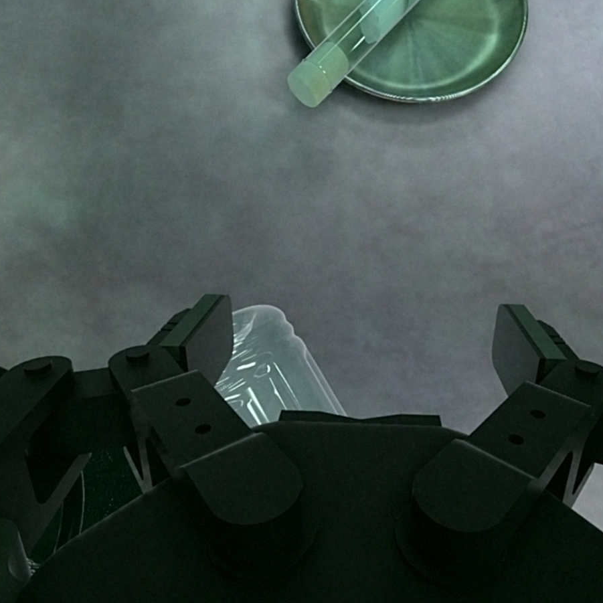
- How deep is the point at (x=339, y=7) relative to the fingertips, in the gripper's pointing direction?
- 182 millimetres
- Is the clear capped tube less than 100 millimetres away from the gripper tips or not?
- no
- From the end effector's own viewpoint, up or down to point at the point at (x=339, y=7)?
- up
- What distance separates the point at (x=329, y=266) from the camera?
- 245 millimetres
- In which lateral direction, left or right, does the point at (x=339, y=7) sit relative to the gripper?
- left
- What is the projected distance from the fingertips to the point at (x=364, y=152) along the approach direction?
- 131 millimetres
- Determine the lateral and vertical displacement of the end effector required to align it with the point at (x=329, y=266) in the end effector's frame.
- left: 20 millimetres, then down: 12 millimetres
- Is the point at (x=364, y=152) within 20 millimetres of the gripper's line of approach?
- no
